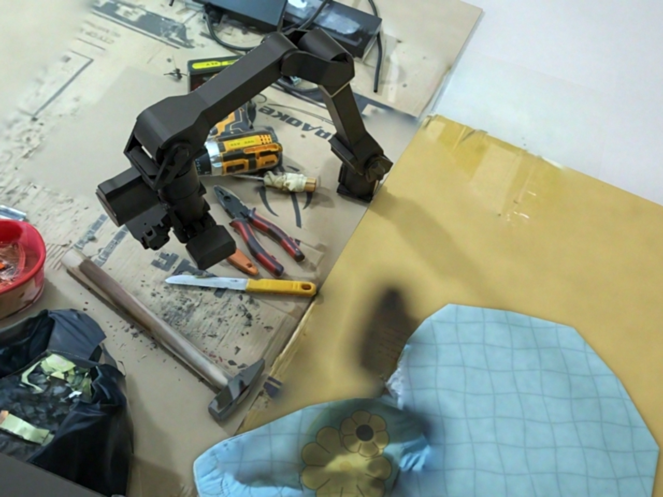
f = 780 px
The scene depth at the yellow handled knife located at (x=246, y=284) is 124 cm.
The front-to-back separation from the wooden handled hammer located at (x=231, y=400) back to the screwdriver located at (x=274, y=178) is 27 cm.
The z-distance from the camera to the red plastic container located at (x=31, y=287) is 114 cm.
